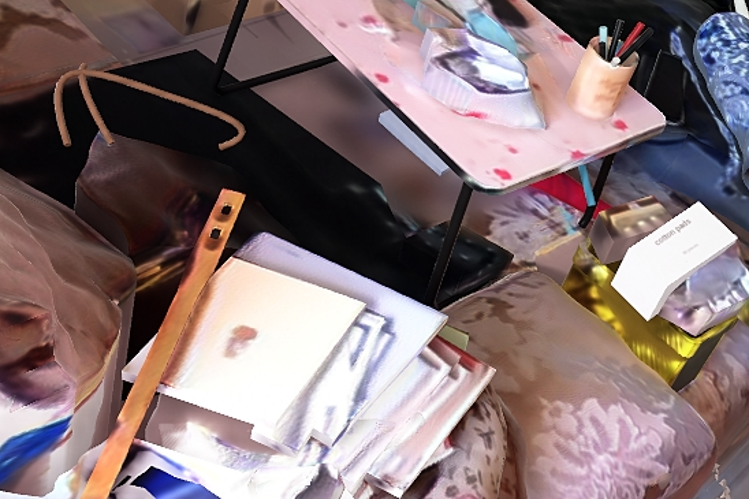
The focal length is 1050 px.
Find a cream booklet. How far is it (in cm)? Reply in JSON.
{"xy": [234, 372], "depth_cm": 94.7}
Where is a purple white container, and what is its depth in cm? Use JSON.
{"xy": [491, 77], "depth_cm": 137.8}
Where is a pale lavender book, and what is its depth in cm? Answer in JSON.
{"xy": [347, 386], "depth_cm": 96.2}
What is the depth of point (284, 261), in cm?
110.4
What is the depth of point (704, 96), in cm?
187.6
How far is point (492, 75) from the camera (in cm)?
137.8
